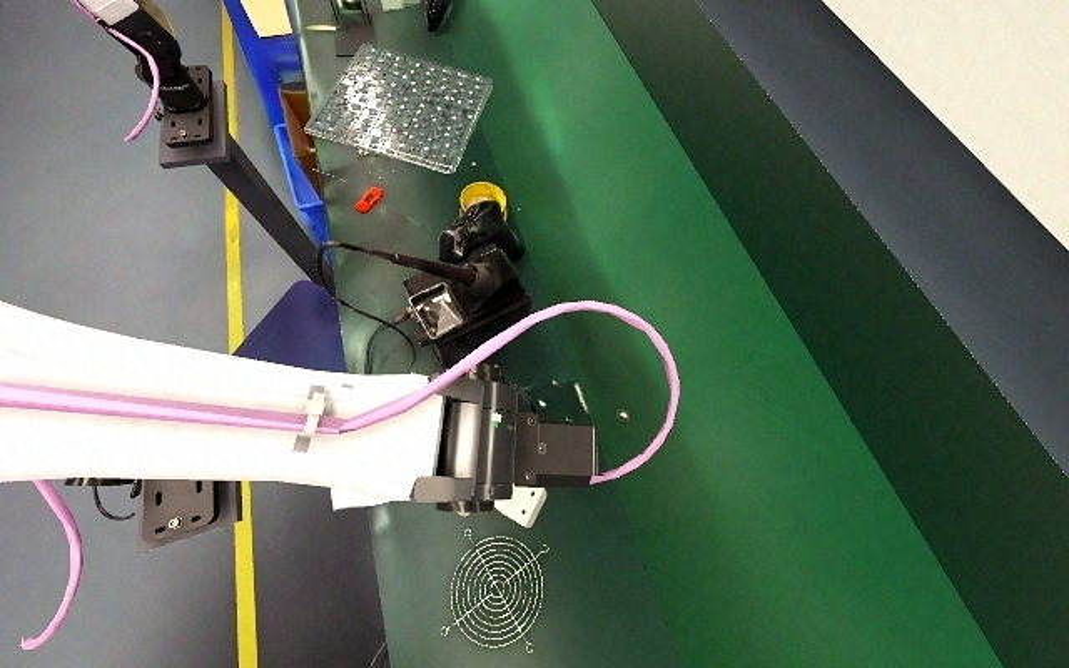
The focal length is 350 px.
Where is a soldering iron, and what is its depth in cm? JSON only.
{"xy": [428, 266], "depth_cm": 35.0}
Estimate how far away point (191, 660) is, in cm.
91.1
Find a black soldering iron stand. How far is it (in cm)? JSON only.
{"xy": [495, 271], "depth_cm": 44.0}
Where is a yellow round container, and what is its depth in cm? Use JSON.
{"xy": [476, 191], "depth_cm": 63.8}
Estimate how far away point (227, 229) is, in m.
1.384
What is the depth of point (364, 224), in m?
0.614
